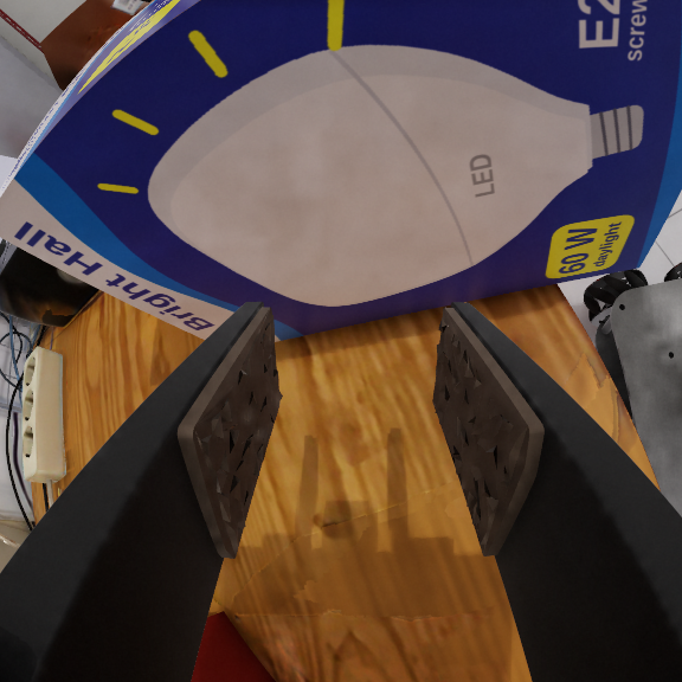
[request] is it lined up with the surface at (x=373, y=391) within 3 cm or not
(yes/no)
[reply] no
[request] Along the approach direction, how far must the gripper still advance to reach the cream power strip at (x=46, y=380)?
[reply] The gripper's remaining advance to be level with the cream power strip at (x=46, y=380) is 20.7 cm.
[request] So is the surface at (x=554, y=323) left of the fingers, or right of them?
[reply] The side of the gripper that the surface at (x=554, y=323) is on is the right.
[request] Estimate how far the cream power strip at (x=46, y=380) sits to the left or right of the gripper tips.
[reply] The lateral shift required before the jaws line up with the cream power strip at (x=46, y=380) is 35.6 cm left.
[request] Looking at the image, is the surface at (x=37, y=431) situated on the gripper's left or right?
[reply] Compared with the jaws, the surface at (x=37, y=431) is off to the left.
[request] How far in the gripper's pointing direction does the surface at (x=373, y=391) lie beyond the fingertips?
[reply] The gripper's remaining advance to be level with the surface at (x=373, y=391) is 10.2 cm.
[request] How far vertically does the cream power strip at (x=46, y=380) sit from the gripper's forward line, in the gripper's own frame?
[reply] From the hand camera's perspective, the cream power strip at (x=46, y=380) is offset from the gripper centerline by 13.2 cm down.
